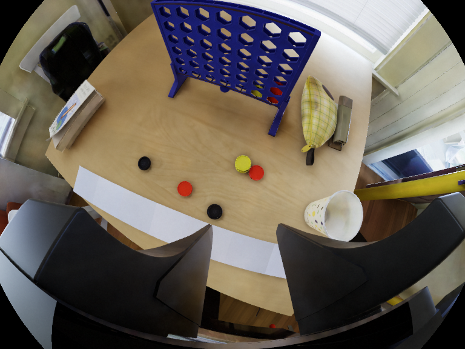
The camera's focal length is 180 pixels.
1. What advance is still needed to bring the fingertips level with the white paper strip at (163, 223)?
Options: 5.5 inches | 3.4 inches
5.5 inches
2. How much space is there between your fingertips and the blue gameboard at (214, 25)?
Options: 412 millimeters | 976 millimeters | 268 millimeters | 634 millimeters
268 millimeters
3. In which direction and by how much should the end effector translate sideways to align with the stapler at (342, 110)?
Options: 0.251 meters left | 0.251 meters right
0.251 meters right
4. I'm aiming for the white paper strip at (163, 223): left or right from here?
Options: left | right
left
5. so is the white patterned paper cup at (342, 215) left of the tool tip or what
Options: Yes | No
No
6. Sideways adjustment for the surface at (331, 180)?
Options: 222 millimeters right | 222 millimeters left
222 millimeters right
